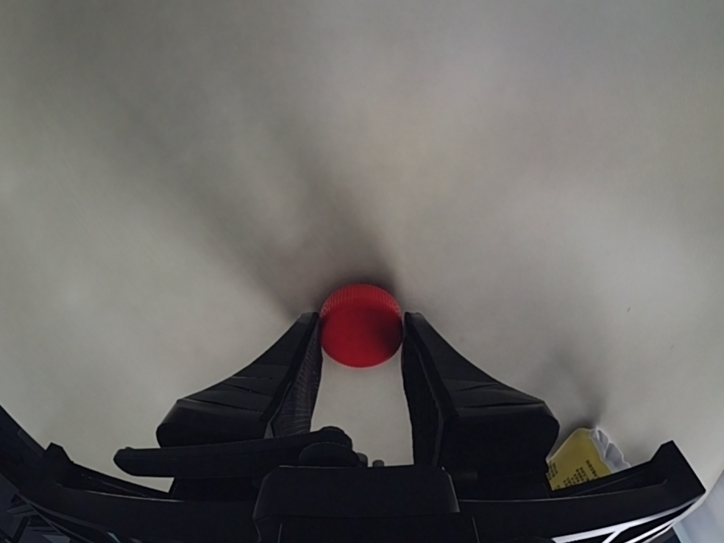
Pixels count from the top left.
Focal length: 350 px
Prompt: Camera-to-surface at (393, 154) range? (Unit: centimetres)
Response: 10.8

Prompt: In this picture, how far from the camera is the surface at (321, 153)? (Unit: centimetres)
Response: 10.8

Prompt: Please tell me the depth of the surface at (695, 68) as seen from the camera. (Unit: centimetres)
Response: 8.7

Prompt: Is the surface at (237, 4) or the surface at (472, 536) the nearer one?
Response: surface at (472, 536)

